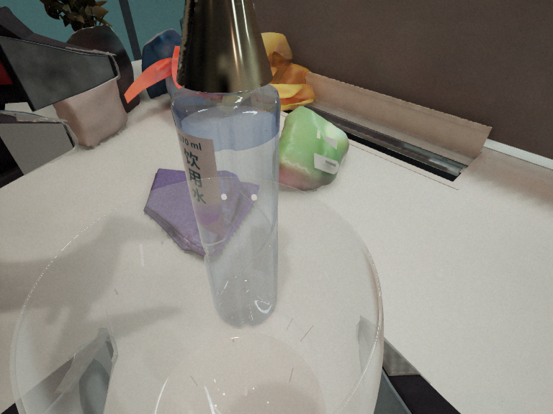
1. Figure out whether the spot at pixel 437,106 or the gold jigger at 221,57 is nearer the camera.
The gold jigger at 221,57 is closer to the camera.
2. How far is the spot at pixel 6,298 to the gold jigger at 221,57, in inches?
I'd say 13.1 in.
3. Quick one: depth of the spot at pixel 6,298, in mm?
The spot at pixel 6,298 sits about 314 mm away.
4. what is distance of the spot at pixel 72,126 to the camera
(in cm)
About 51.1 cm.
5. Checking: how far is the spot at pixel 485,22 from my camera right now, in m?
It's roughly 0.461 m from the lens.
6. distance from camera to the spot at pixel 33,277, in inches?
Around 13.1 in.
